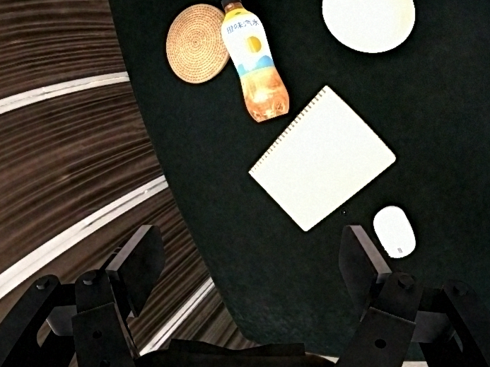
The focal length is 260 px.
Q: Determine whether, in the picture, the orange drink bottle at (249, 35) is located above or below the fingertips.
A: Above.
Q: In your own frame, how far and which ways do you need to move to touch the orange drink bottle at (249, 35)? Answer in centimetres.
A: 1.6 centimeters left / 16.1 centimeters up / 28.8 centimeters forward.
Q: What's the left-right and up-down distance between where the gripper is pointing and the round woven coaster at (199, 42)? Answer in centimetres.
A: 11.2 centimeters left / 17.8 centimeters up.
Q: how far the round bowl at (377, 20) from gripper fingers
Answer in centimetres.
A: 35.8 centimeters.
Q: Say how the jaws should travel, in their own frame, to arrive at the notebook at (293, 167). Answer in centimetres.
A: 5.4 centimeters right / 5.1 centimeters down / 33.2 centimeters forward.
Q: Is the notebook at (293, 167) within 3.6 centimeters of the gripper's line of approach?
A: No.
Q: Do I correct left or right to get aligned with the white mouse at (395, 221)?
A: Right.
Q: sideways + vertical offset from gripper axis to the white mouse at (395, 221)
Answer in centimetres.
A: 21.2 centimeters right / 10.9 centimeters down.
